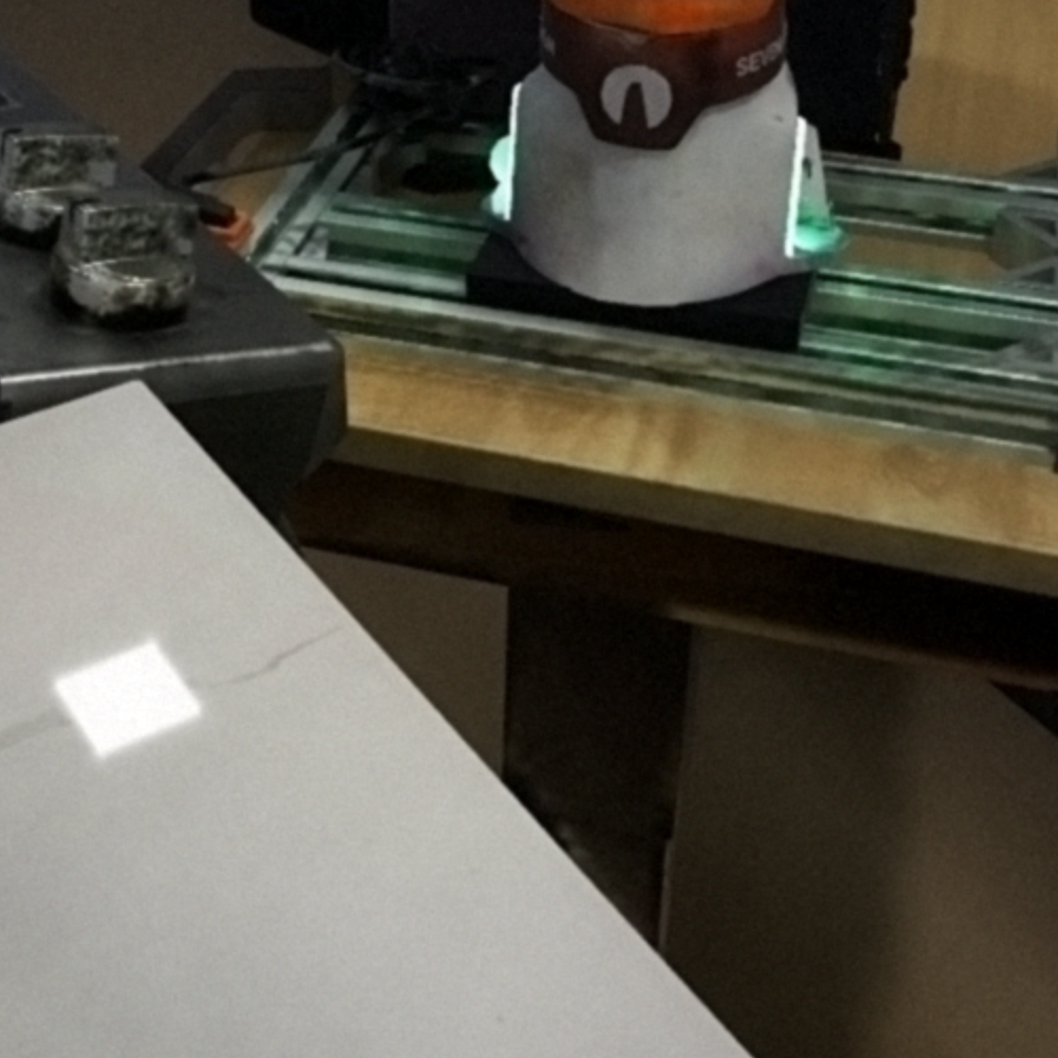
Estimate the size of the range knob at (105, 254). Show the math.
Physical size ≈ 5.2 cm
Edges: (52, 249), (196, 265)
Size in pixels = sqrt((196 - 52)^2 + (265 - 249)^2) = 145 px
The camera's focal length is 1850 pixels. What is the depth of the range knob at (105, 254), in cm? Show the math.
Depth = focal length * physical size / size in pixels = 1850 * 5.2 / 145 = 66.3 cm
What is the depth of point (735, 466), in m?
0.900
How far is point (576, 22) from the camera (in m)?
0.895
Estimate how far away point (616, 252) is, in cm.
93.4
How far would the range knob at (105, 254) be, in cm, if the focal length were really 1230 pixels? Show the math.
Depth = focal length * physical size / size in pixels = 1230 * 5.2 / 145 = 44.1 cm
